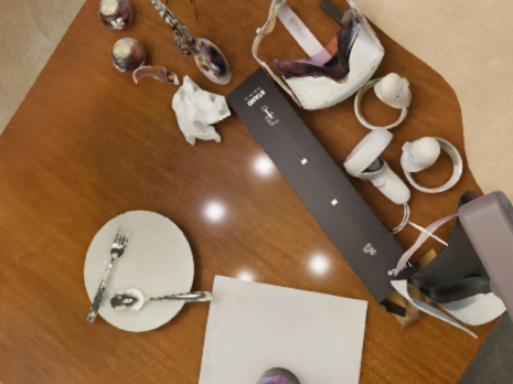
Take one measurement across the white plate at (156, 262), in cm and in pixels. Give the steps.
Actual size ≈ 22.0 cm
Edge pixels: (112, 324), (165, 217)
Size in the image = √((165 − 112)² + (324 − 217)²) = 119 px
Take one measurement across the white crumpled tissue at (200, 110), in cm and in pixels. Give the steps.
Actual size ≈ 10.4 cm
Edge pixels: (185, 137), (211, 92)
Size in the image = √((211 − 185)² + (137 − 92)²) = 52 px
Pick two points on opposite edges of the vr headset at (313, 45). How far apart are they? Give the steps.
Actual size ≈ 18.8 cm
Edge pixels: (275, 81), (356, 6)
Size in the image = √((356 − 275)² + (81 − 6)²) = 110 px
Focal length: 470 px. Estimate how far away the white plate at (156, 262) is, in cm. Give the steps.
Depth = focal length × actual size / size in the image = 470 × 22.0 / 119 = 86.9 cm
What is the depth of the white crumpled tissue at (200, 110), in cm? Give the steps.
Depth = focal length × actual size / size in the image = 470 × 10.4 / 52 = 94.0 cm
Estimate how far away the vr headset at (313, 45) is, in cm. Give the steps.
Depth = focal length × actual size / size in the image = 470 × 18.8 / 110 = 80.3 cm
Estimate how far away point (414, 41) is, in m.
0.850
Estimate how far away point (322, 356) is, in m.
0.813
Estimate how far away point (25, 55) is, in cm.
198.3
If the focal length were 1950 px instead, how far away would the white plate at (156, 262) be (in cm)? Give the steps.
Depth = focal length × actual size / size in the image = 1950 × 22.0 / 119 = 360.5 cm
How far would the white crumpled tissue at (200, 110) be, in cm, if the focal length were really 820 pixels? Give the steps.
Depth = focal length × actual size / size in the image = 820 × 10.4 / 52 = 164.0 cm
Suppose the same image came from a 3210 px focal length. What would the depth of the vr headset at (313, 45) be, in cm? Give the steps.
Depth = focal length × actual size / size in the image = 3210 × 18.8 / 110 = 548.6 cm
